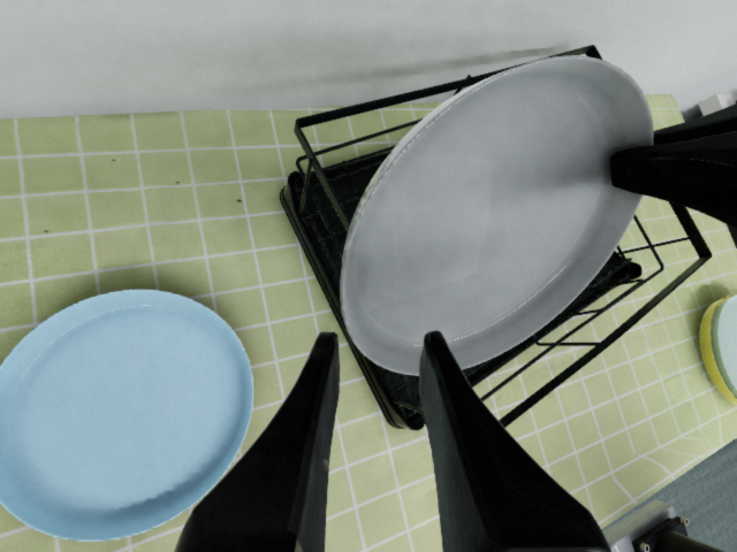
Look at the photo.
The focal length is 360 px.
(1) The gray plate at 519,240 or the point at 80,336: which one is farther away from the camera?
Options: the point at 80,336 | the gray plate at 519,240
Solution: the point at 80,336
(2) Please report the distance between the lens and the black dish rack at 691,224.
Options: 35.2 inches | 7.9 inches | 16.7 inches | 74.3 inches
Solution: 16.7 inches
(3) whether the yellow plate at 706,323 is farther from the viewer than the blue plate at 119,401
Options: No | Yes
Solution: Yes
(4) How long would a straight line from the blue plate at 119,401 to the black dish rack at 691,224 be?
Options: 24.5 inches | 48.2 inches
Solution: 24.5 inches
